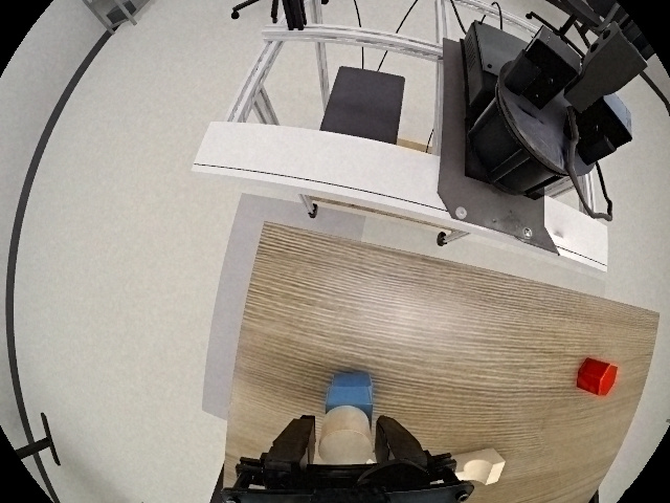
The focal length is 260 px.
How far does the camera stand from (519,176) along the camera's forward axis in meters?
0.17

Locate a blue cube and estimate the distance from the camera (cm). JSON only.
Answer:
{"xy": [366, 380], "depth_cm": 17.9}

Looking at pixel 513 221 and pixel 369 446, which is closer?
pixel 369 446

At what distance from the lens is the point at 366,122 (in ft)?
1.60

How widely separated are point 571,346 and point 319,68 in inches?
29.02

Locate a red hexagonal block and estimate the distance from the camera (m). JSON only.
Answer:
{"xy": [602, 373], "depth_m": 0.146}

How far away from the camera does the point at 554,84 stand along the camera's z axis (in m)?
0.10

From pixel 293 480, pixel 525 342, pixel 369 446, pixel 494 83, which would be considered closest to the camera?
pixel 293 480

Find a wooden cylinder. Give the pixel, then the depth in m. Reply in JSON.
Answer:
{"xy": [351, 434], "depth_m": 0.109}

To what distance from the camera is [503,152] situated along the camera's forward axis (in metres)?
0.16

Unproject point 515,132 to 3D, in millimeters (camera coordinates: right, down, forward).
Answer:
(122, -80, 133)

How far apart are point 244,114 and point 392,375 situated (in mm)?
320

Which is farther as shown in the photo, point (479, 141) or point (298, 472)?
point (479, 141)

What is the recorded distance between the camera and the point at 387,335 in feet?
0.66

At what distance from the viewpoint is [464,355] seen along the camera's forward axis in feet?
0.64

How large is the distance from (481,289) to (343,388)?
0.14 metres

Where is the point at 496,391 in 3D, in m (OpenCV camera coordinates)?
(0.154, 0.133, 0.189)

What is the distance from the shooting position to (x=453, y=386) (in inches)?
7.56

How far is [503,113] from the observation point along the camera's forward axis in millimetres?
136

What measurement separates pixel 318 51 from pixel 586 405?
32.48 inches
